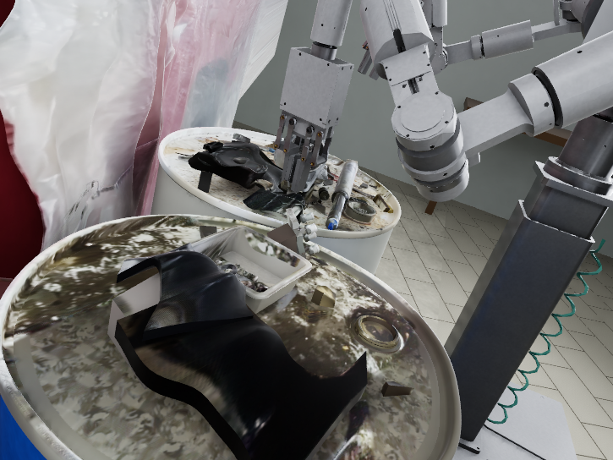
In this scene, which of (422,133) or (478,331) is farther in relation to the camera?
(478,331)

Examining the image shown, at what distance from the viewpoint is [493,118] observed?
57.1cm

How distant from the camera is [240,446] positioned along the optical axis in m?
0.450

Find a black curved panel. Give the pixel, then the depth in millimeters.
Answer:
(231, 352), 531 millimeters

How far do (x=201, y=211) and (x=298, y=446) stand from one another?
0.617m

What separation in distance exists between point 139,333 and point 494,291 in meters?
0.816

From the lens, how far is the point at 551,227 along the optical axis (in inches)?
40.66

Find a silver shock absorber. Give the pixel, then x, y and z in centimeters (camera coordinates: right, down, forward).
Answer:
[343,183], at (8.7, -11.1, 119.9)

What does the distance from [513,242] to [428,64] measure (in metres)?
0.614

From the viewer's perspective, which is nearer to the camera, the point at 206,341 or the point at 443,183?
the point at 206,341

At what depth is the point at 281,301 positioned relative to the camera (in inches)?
29.79

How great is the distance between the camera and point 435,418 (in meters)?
0.629

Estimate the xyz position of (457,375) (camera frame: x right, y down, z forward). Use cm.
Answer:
(35.0, 34.0, 119.4)

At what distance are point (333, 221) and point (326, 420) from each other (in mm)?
540

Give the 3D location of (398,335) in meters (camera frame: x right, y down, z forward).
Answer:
(0.134, 0.154, 0.748)

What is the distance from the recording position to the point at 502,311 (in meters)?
1.111

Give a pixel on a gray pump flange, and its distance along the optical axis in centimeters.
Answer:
[281,234], 84.0 centimeters

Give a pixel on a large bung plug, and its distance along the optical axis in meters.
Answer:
(389, 336), 0.752 meters

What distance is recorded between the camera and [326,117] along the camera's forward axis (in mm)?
752

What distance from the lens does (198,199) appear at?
0.997 meters

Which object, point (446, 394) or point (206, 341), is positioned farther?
point (446, 394)
